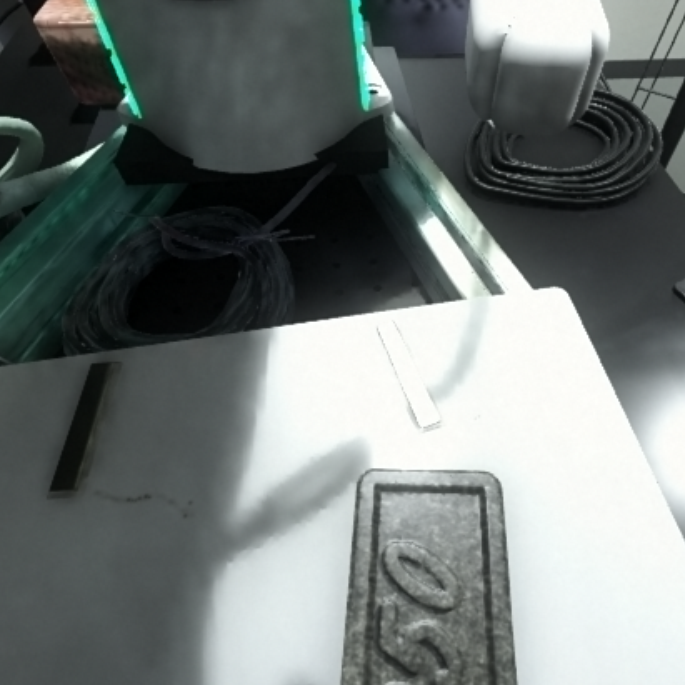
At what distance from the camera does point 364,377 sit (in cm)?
21.1

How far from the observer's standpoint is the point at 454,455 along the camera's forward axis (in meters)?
0.184

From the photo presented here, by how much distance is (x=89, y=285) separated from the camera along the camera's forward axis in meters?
0.313

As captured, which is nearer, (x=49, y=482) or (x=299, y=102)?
(x=49, y=482)

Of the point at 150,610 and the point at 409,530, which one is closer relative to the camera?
the point at 409,530

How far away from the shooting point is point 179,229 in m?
0.339

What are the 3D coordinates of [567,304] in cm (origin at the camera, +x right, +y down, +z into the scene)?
(11.9, -1.8, 22.1)

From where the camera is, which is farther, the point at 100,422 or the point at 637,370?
the point at 637,370

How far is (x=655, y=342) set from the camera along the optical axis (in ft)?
0.878

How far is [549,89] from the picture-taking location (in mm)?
347

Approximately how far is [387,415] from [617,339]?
0.590ft

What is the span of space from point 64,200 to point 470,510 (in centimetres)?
31.3

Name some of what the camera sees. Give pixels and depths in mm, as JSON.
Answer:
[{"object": "dark cable coil", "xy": [120, 279], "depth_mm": 320}, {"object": "black cable coil", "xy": [644, 135], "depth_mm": 385}, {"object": "white case", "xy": [544, 74], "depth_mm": 339}]

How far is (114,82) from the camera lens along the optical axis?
46.9 cm

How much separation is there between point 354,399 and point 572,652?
4.99 inches

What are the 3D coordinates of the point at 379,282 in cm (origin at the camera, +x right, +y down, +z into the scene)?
(3.1, -3.7, 31.4)

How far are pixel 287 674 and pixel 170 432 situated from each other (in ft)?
0.344

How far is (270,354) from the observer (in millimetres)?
225
